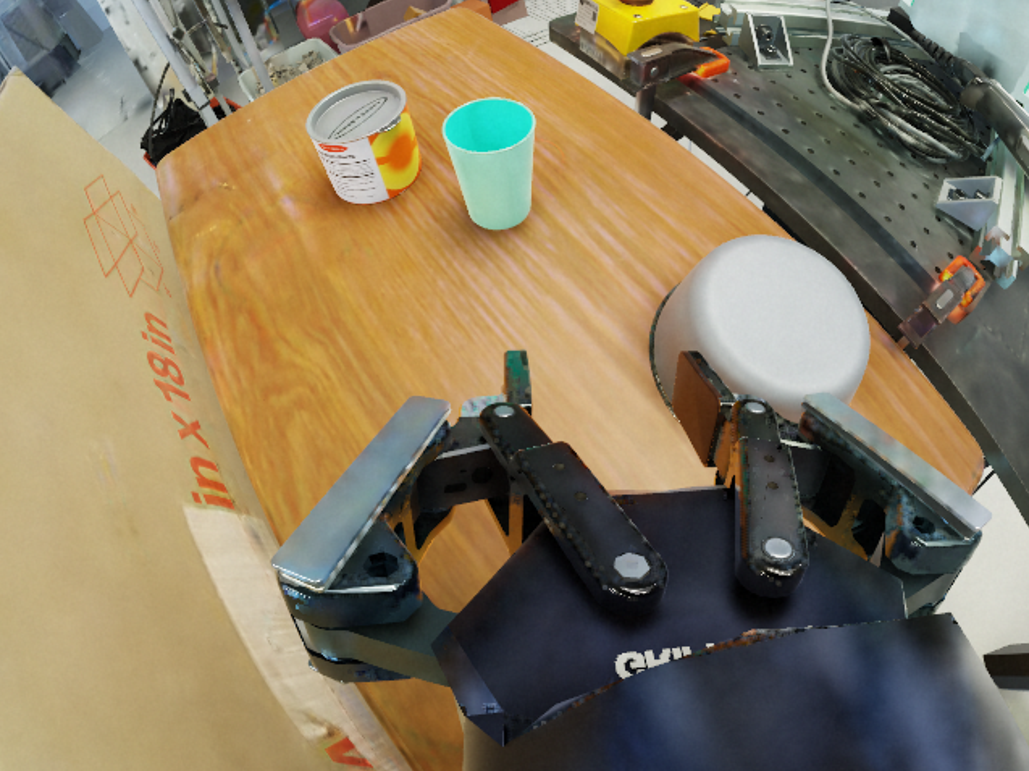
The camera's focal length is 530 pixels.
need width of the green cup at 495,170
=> About 0.043 metres across.
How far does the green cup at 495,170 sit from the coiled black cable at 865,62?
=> 0.351 metres
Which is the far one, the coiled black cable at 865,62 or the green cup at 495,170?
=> The coiled black cable, by depth.
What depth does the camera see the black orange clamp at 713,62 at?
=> The depth is 0.358 metres.
